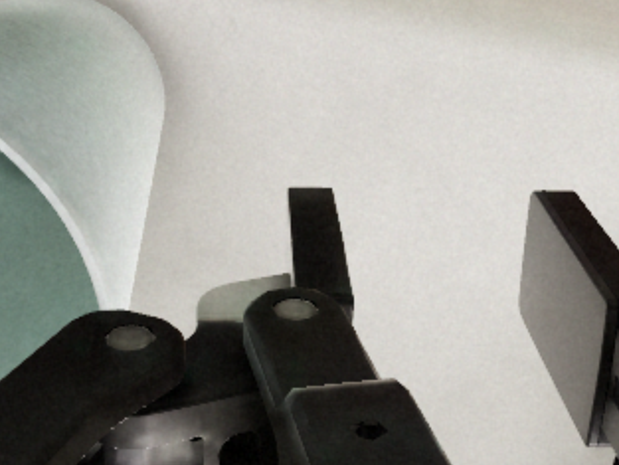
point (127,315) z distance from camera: 12.2 centimetres
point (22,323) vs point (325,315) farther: point (22,323)
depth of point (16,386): 10.9 centimetres
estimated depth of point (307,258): 14.2 centimetres
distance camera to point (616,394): 13.8 centimetres
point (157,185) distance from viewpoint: 30.2 centimetres
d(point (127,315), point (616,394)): 6.1 centimetres
